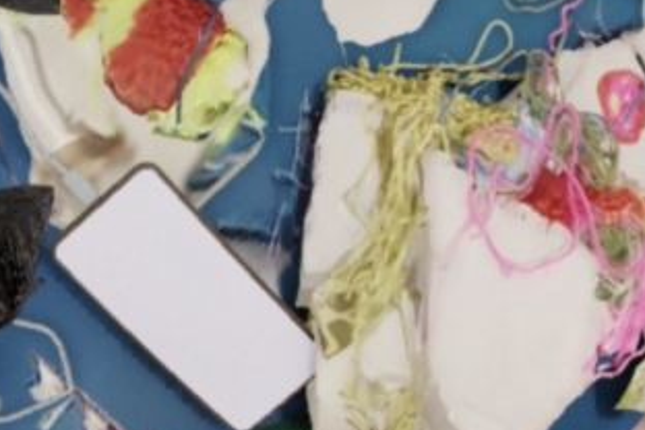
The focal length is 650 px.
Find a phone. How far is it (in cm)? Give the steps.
Pixel: (201, 338)
Opposite edges: (141, 347), (240, 256)
Size in the image = √((240 − 141)² + (347 − 256)²) = 134 px
True size ≈ 7.3 cm
Distance from the camera = focal length × true size ÷ size in the image = 650 × 7.3 ÷ 134 = 35.4 cm
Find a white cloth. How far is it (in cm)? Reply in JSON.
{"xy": [534, 327], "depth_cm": 32.5}
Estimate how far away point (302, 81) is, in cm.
37.3
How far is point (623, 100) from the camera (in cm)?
41.5
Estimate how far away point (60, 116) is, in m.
0.340
